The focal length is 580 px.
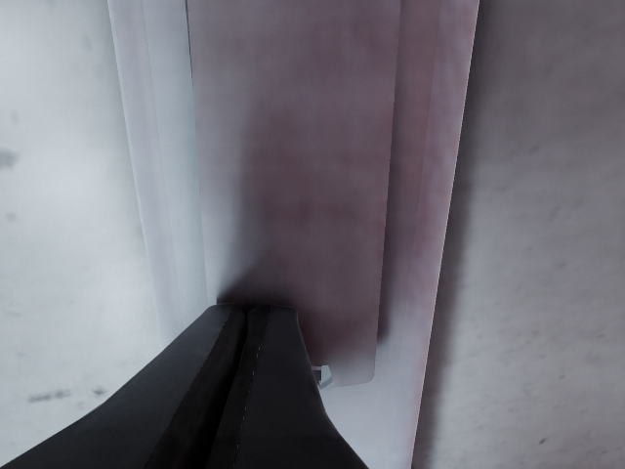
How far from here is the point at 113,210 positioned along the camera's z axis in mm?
107

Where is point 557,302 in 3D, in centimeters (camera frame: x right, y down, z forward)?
(4.9, 1.4, 11.5)

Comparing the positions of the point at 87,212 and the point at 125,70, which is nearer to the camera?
the point at 125,70

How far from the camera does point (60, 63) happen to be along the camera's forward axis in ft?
0.31

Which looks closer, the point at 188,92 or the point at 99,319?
the point at 188,92

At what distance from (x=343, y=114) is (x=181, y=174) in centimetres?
2.4

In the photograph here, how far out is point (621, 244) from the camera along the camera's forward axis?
0.11 m

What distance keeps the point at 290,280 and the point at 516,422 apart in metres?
0.08

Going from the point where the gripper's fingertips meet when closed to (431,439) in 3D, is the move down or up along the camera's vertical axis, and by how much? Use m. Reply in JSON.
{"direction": "down", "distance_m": 0.031}

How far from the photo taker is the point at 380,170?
0.08 m

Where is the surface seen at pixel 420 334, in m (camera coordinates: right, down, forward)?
(0.018, 0.016, 0.095)

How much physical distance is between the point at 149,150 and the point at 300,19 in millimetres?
27

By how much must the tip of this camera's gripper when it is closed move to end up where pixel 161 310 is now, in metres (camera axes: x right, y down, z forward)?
(-0.015, -0.005, 0.007)

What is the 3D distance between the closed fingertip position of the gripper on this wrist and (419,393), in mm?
35

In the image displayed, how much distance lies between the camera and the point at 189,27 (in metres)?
0.07

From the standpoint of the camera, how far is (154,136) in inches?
3.03

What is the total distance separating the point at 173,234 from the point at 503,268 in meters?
0.06

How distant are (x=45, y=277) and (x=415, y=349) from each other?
7.3 centimetres

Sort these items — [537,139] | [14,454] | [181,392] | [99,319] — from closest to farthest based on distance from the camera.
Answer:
[181,392] → [537,139] → [99,319] → [14,454]

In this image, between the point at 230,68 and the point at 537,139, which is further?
the point at 537,139

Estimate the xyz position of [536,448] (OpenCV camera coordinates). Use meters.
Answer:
(0.052, 0.050, 0.136)

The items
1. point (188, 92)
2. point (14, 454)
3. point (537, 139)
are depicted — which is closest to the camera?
point (188, 92)

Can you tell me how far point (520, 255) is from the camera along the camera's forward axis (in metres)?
0.11

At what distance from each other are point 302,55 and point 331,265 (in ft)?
0.09

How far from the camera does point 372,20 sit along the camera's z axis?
0.07 meters

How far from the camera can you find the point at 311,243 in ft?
0.26

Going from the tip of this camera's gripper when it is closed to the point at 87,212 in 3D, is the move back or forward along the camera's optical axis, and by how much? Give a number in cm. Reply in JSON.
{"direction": "forward", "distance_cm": 2.1}
